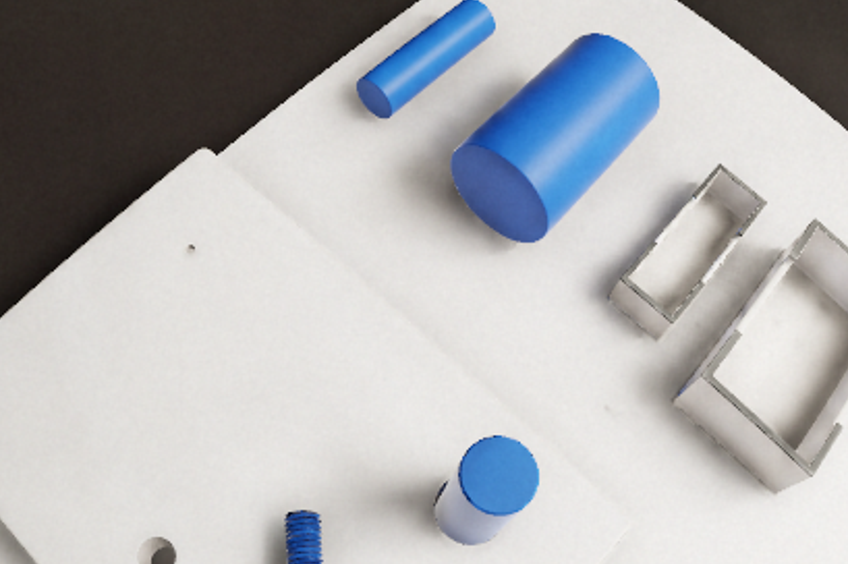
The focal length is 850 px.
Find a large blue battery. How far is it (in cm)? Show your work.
Position in the image: (562, 139)
Endpoints: (516, 93), (601, 178)
Size in pixels = sqrt((601 - 516)**2 + (178 - 93)**2) = 120 px
True size ~ 3.2 cm
Depth = focal length * true size / size in pixels = 850 * 3.2 / 120 = 22.7 cm
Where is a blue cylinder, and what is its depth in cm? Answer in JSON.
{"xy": [486, 504], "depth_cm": 15.5}
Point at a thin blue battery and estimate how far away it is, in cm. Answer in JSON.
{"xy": [407, 75], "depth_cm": 23.8}
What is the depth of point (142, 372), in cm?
20.3
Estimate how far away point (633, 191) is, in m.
0.239
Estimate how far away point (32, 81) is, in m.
0.263
